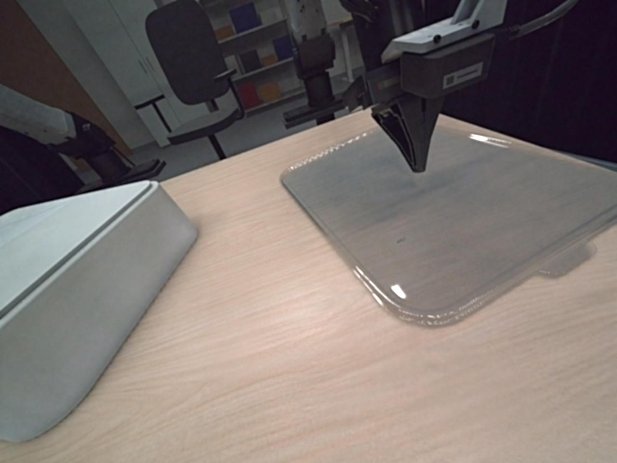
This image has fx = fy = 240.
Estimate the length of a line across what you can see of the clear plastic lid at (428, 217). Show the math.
Physical size ≈ 23.7 cm
Edges: (340, 257), (571, 153)
Size in pixels = √((571 − 340)² + (257 − 153)²) = 253 px
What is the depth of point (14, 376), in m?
0.15
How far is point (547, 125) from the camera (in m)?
1.11
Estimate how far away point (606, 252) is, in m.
0.16
